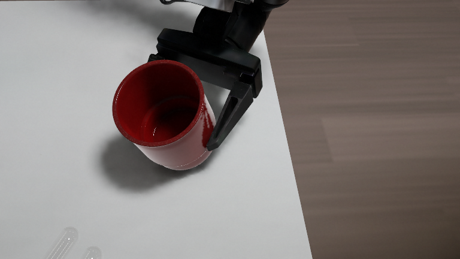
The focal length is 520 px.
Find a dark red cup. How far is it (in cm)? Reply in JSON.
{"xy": [172, 130], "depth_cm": 52.5}
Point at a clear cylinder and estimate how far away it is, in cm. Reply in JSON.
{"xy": [57, 247], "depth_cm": 43.1}
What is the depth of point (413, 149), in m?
1.56
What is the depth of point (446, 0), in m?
2.13
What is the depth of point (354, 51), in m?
1.88
